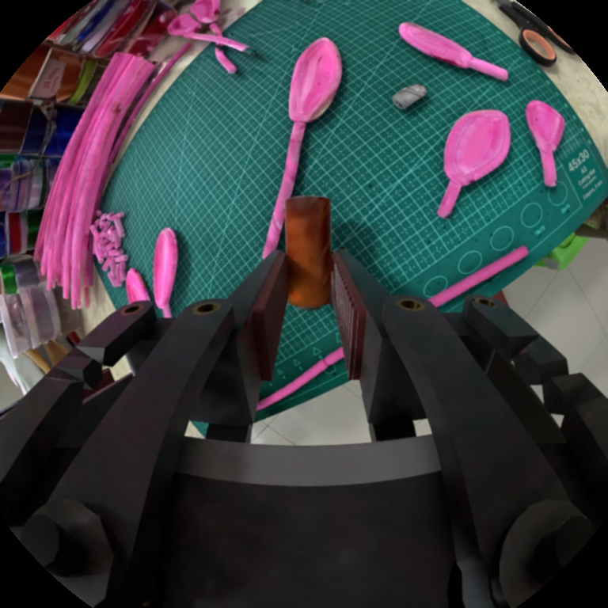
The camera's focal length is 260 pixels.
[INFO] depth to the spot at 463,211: 0.12 m
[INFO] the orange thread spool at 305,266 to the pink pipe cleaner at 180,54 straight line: 0.25 m
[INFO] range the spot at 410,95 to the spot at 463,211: 0.07 m
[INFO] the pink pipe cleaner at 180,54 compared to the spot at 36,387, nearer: The spot at 36,387
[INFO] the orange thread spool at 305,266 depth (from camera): 0.11 m
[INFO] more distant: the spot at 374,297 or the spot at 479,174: The spot at 479,174
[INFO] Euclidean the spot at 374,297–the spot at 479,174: 0.11 m
